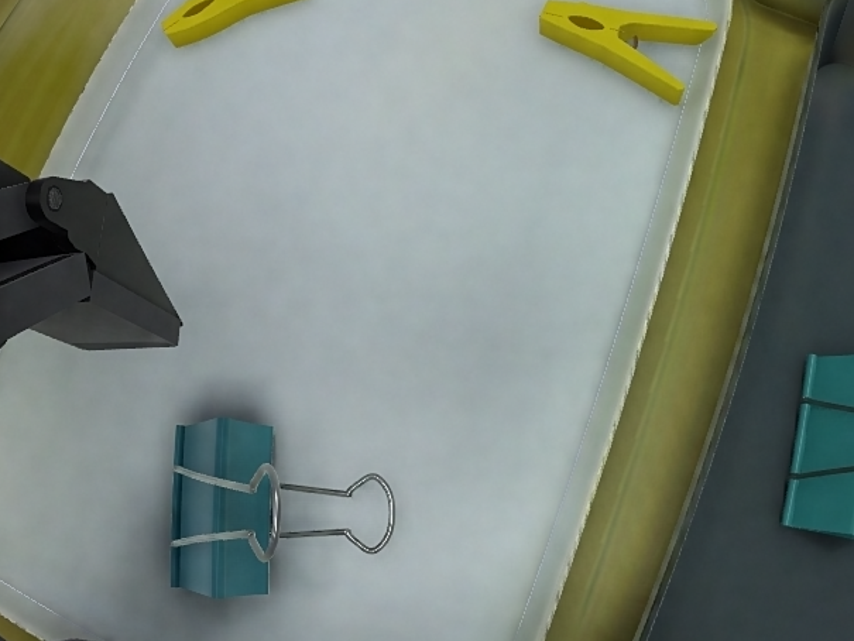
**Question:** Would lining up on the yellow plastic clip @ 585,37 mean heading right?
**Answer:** Yes.

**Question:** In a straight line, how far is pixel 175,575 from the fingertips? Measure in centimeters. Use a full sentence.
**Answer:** Right now, pixel 175,575 is 5.7 centimeters from the gripper tips.

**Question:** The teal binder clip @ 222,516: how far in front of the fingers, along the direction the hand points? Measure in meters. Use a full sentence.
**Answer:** The teal binder clip @ 222,516 lies ahead of the gripper tips, along the gripper axis, by 0.034 meters.

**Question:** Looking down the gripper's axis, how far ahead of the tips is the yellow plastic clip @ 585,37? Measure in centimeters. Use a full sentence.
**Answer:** Along the tool axis, the yellow plastic clip @ 585,37 sits beyond the tool tip by 4.7 centimeters.

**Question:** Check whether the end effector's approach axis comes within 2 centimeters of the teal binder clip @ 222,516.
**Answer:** Yes.

